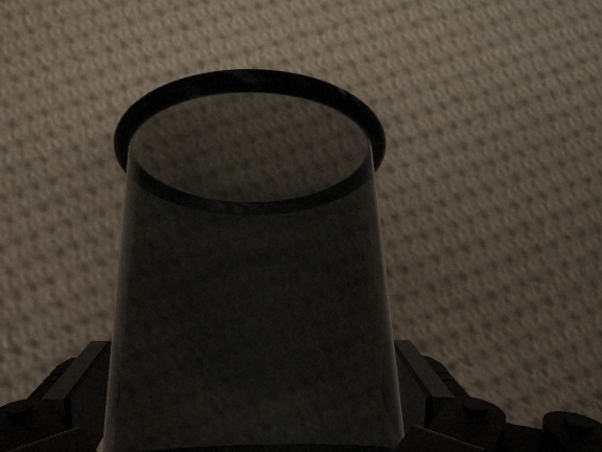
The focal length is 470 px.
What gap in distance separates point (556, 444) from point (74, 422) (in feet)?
0.334

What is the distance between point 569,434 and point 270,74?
4.03 inches

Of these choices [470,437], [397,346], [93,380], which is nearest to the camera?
[470,437]

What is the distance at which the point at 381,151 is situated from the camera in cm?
15.6

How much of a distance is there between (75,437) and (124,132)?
0.287 feet

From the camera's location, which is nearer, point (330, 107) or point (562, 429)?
point (562, 429)

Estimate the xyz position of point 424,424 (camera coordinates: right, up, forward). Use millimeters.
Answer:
(28, -45, 112)

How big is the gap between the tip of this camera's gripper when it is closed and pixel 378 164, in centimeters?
7.8

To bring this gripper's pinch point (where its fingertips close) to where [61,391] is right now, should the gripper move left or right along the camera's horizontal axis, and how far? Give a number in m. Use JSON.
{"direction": "left", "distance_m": 0.040}

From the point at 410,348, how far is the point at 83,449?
0.298 feet

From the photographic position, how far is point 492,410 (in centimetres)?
10.4

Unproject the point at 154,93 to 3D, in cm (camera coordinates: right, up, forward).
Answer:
(-4.0, 3.6, 12.5)

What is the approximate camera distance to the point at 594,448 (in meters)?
0.093

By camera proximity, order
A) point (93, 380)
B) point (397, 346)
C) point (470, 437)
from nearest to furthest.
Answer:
point (470, 437), point (93, 380), point (397, 346)

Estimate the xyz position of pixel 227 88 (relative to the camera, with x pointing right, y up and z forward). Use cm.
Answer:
(-1.9, 3.6, 12.1)

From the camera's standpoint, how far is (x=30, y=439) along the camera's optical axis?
0.086 metres

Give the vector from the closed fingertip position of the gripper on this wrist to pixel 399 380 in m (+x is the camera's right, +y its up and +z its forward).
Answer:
(0.042, 0.002, -0.018)

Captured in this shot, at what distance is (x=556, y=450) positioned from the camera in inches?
3.76

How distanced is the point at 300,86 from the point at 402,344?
0.258ft

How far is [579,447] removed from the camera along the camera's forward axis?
9.3 cm

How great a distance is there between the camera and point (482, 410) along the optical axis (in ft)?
0.332

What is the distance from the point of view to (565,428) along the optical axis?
0.324 feet

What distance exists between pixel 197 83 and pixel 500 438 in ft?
0.346

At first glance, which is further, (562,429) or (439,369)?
(439,369)

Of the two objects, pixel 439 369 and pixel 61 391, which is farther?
pixel 439 369

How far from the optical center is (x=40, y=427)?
90mm
